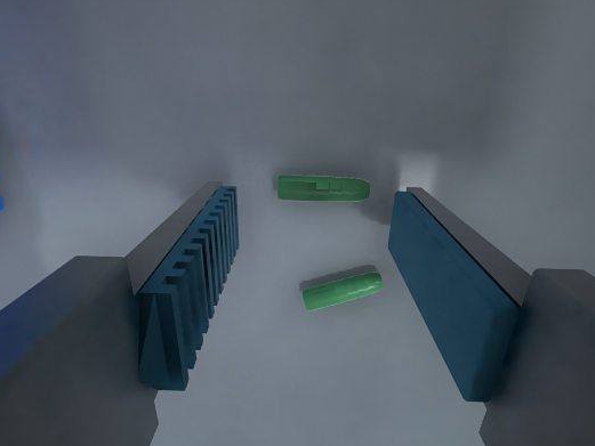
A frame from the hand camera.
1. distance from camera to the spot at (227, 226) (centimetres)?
It's roughly 7.6 centimetres from the lens.
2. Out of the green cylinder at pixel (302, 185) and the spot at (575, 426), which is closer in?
The spot at (575, 426), by the look of it.
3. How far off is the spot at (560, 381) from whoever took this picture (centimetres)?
It's 3.4 centimetres away.
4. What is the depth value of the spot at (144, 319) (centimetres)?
Roughly 4.2 centimetres.
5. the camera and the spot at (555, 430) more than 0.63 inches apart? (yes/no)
Yes.
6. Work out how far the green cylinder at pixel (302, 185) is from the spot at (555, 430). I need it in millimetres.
It comes to 69 millimetres.
